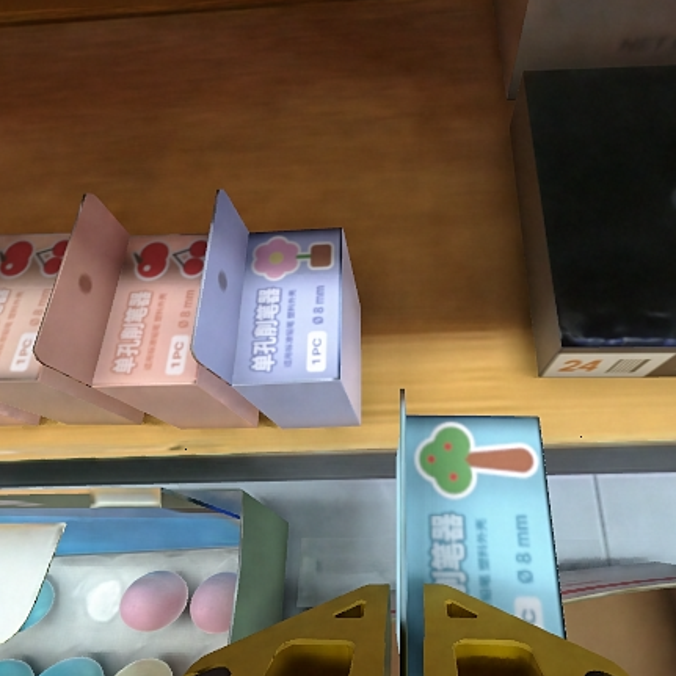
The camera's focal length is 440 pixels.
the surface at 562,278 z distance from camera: 16.0 cm
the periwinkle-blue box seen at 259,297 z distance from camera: 14.6 cm
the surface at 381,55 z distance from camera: 27.6 cm
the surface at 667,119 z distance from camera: 18.4 cm
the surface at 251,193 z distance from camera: 24.4 cm
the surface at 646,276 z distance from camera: 15.4 cm
